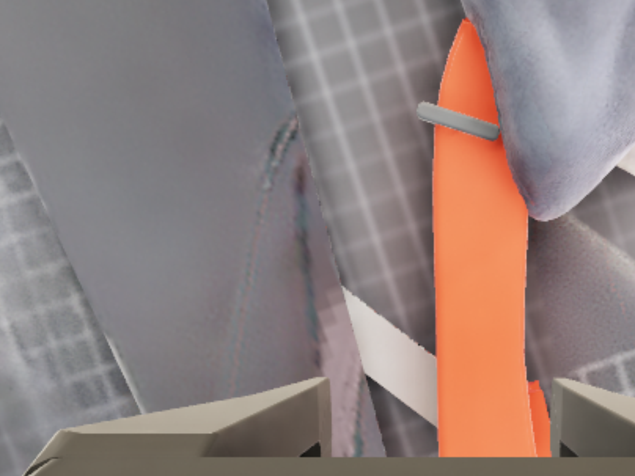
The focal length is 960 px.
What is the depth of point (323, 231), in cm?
24.0
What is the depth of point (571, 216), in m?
0.24
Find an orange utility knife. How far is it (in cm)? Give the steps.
Pixel: (472, 269)
Edges: (434, 242), (527, 235)
Span in pixels = √((527 - 434)² + (242 - 235)²) = 93 px
True span ≈ 2.2 cm
Depth = focal length · true span / span in pixels = 960 · 2.2 / 93 = 22.7 cm
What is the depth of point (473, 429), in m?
0.23
